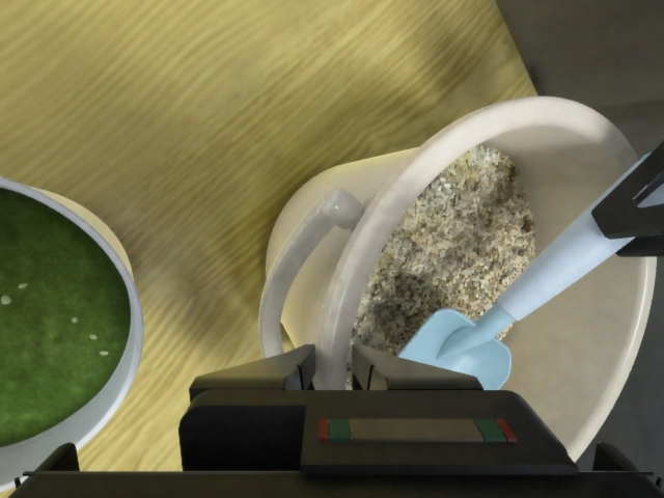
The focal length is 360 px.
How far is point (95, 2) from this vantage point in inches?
8.84

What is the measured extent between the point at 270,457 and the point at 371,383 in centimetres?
3.4

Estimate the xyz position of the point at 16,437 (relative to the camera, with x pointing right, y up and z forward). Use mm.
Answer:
(-146, -87, 167)

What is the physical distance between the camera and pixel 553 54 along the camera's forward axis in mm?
355

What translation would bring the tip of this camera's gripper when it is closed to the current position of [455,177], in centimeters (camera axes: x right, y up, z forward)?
(7.0, 8.8, 5.3)

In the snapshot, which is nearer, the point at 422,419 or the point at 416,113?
the point at 422,419

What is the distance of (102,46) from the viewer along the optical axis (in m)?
0.23

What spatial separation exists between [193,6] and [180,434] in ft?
0.90

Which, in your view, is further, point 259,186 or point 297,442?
point 259,186

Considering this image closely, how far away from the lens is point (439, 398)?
2.83 inches

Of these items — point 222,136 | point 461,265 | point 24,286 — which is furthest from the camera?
point 222,136

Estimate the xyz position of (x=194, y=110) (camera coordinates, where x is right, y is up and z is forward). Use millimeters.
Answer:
(-98, 99, 258)

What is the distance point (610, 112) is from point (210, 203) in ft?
1.29

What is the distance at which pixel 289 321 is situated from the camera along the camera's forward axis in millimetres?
226

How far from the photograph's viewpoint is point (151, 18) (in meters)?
0.24

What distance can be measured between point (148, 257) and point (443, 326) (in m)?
0.21

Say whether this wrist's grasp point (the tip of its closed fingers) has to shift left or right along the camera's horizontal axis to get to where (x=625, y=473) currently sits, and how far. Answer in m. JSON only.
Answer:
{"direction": "right", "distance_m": 0.045}

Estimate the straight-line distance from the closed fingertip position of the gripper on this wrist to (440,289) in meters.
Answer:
0.13

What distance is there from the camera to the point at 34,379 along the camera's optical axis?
167 millimetres

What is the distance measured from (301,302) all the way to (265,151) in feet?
0.47

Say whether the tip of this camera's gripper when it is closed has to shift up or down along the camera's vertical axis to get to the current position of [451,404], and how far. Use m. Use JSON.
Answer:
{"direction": "up", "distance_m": 0.017}

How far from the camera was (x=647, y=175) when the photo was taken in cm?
15.2

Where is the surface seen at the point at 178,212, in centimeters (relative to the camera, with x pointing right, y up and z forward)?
(-11.2, 2.7, 26.6)

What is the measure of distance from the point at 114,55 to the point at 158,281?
15.3cm

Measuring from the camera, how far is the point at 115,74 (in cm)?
23.5

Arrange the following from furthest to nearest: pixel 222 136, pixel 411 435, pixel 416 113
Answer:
pixel 416 113 > pixel 222 136 > pixel 411 435

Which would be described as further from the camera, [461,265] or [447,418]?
[461,265]
